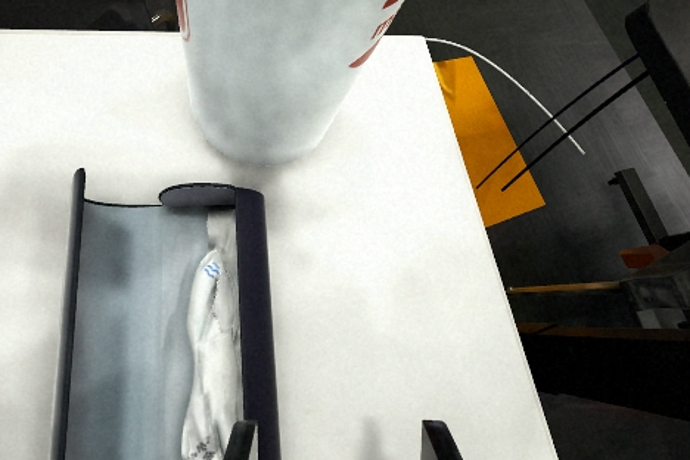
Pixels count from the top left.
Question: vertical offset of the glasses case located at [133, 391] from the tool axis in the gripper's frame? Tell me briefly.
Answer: It's 2.0 centimetres down in the gripper's frame.

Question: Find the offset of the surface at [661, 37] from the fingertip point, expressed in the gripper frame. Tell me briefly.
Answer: 22.5 centimetres right, 17.2 centimetres up and 14.7 centimetres forward, gripper frame.

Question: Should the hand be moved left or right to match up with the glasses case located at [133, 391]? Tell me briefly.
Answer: I'd say left.

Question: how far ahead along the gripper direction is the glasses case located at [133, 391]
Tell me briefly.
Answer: The glasses case located at [133, 391] is 5.0 centimetres ahead.

